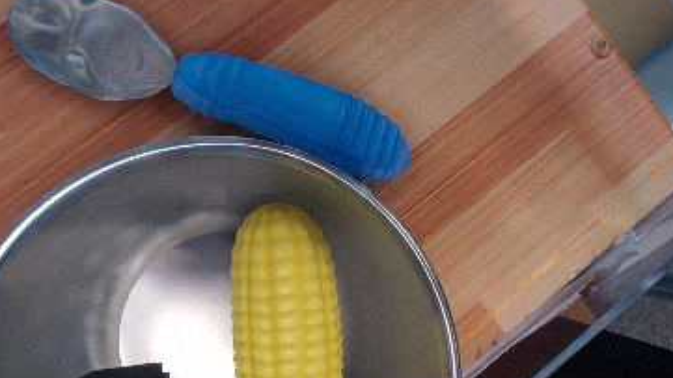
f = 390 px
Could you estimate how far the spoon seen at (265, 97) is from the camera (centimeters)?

Close to 11.7 cm.

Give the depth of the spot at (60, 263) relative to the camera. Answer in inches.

Roughly 3.8 in from the viewpoint.

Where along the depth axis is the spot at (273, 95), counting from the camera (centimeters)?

It's about 11.8 cm away.

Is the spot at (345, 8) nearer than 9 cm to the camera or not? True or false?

False.

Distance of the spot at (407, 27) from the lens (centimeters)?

About 15.0 cm.

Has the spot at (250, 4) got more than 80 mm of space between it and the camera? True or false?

True.

